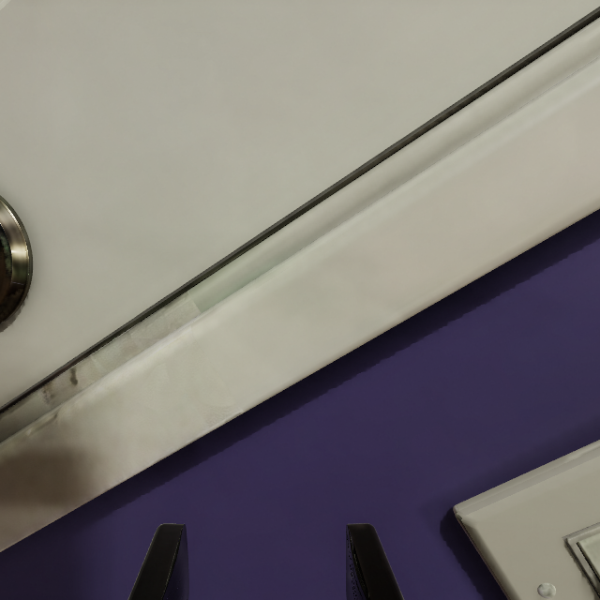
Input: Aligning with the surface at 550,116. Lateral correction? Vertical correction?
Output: 8 centimeters right; 12 centimeters up.
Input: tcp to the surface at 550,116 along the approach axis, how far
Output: 3 centimeters.
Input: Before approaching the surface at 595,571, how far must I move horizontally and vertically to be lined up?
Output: 12 centimeters right; 3 centimeters down.
